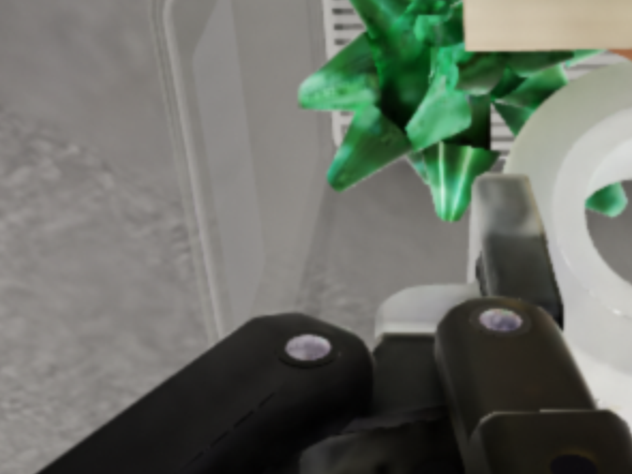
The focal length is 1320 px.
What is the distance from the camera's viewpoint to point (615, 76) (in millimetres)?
206

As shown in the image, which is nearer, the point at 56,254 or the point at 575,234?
the point at 575,234

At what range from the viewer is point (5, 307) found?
28.9cm

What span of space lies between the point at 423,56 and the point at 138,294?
9.3 centimetres

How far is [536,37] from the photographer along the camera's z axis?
0.169m

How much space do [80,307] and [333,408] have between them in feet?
0.592

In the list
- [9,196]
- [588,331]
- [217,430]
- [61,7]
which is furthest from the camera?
[9,196]

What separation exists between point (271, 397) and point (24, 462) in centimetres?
22.6

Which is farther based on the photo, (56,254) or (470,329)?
(56,254)

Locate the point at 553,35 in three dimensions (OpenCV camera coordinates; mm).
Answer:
(31, -26, 169)

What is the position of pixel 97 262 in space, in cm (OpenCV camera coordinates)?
(-4.6, 0.5, 27.8)

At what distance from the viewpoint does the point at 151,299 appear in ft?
0.934

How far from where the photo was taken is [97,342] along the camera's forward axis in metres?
0.295

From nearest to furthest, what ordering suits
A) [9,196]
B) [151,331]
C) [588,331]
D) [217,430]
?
[217,430] < [588,331] < [9,196] < [151,331]

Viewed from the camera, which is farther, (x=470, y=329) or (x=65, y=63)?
(x=65, y=63)

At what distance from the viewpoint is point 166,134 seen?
254 millimetres

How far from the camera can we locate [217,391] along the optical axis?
0.114m

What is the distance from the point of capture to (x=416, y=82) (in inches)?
8.88

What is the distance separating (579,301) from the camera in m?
0.195

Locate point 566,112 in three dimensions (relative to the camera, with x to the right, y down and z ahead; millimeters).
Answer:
(39, -20, 205)

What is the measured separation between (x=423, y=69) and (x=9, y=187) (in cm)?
9.1

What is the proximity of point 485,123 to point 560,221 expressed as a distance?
1.24 inches

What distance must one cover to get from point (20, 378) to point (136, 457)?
0.207 meters
